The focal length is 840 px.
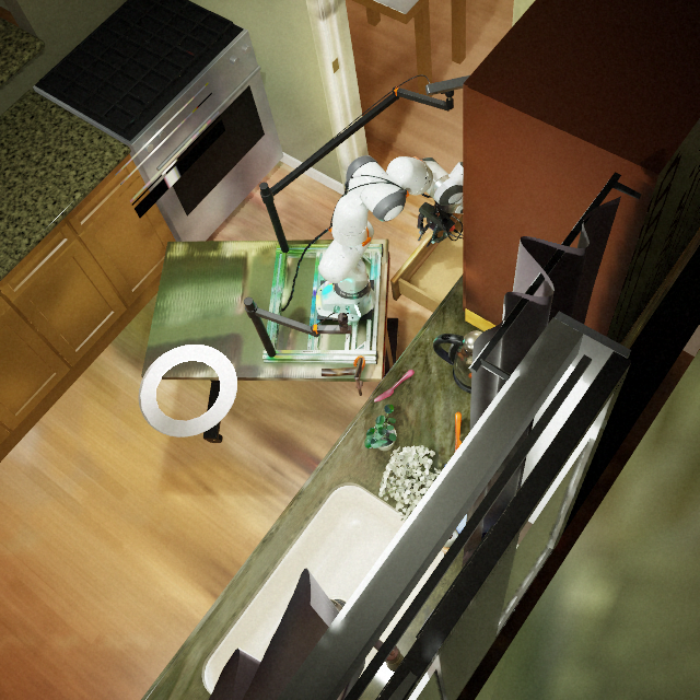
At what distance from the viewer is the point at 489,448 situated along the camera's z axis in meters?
1.273

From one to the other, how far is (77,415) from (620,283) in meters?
2.932

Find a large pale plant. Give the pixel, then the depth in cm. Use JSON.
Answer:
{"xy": [412, 486], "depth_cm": 257.8}

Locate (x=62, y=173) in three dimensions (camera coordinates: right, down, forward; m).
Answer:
(-1.179, -0.726, 3.470)

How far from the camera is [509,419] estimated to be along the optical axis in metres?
1.290

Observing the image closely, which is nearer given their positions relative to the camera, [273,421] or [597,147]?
[597,147]

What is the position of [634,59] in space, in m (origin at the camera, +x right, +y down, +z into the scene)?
(0.527, -0.537, 1.563)

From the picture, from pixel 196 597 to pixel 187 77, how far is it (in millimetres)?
2211

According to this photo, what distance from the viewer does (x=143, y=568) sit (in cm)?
361.7

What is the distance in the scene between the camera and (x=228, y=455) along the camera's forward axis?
3.807 m

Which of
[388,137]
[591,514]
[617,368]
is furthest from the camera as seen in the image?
[388,137]

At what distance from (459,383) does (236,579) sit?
957 millimetres

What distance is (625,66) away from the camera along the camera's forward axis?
1.559m

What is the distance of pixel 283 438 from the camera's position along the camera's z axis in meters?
3.813

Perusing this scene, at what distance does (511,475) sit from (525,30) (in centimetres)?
87.5

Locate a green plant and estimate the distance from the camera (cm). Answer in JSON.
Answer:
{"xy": [383, 432], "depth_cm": 263.1}

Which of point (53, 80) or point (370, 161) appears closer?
point (370, 161)

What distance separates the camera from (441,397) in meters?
2.820

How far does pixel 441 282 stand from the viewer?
321.7 centimetres
